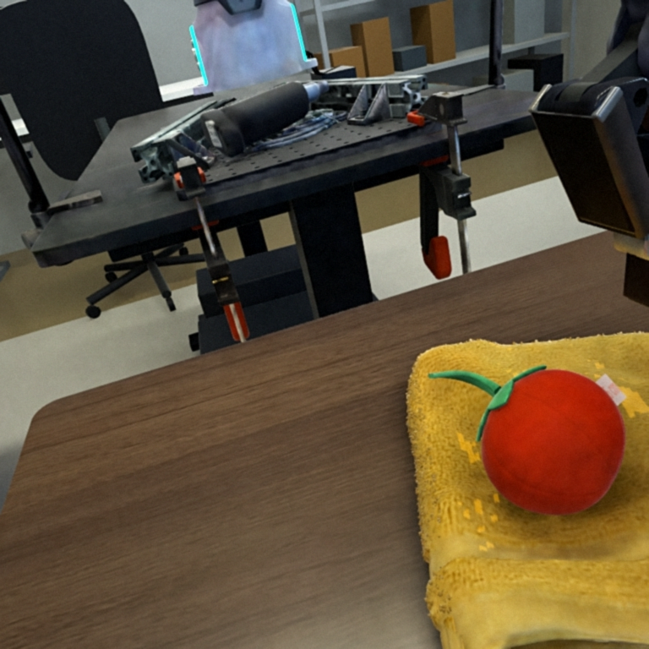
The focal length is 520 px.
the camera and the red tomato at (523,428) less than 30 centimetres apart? yes
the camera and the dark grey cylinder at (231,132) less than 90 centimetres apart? yes
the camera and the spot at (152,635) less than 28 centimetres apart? yes
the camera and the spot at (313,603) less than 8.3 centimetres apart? no
